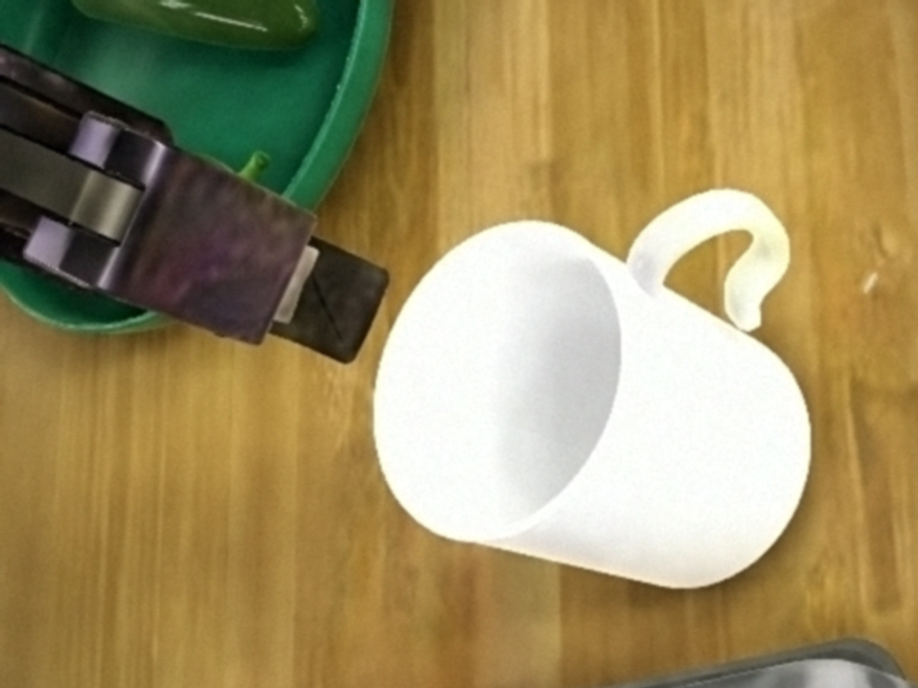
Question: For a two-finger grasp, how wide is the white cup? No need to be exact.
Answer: Approx. 4 inches.

